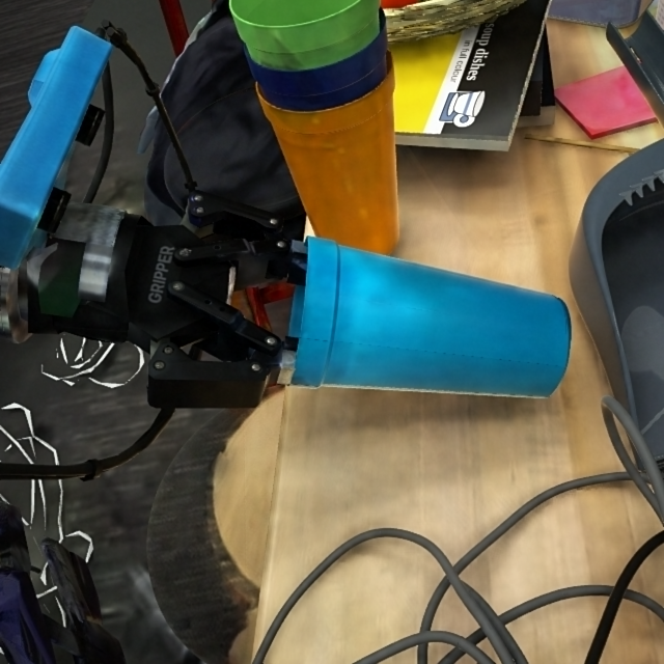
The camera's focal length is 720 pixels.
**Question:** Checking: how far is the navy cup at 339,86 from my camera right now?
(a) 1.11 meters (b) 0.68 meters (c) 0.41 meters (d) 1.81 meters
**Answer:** (c) 0.41 meters

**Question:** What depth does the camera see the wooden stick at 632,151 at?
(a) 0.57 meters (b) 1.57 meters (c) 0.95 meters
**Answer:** (a) 0.57 meters

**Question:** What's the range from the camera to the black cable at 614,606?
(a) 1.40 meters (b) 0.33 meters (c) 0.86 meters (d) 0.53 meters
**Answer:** (b) 0.33 meters

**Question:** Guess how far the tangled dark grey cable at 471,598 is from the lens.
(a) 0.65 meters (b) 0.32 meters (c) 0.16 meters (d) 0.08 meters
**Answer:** (b) 0.32 meters

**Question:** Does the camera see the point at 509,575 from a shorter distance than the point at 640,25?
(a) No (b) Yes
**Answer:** (b) Yes

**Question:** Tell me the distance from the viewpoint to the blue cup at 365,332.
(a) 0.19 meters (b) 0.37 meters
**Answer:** (b) 0.37 meters

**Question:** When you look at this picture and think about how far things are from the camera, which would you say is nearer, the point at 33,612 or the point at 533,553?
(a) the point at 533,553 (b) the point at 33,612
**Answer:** (a) the point at 533,553

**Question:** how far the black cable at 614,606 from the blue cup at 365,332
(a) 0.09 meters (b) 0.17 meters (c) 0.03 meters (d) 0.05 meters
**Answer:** (b) 0.17 meters

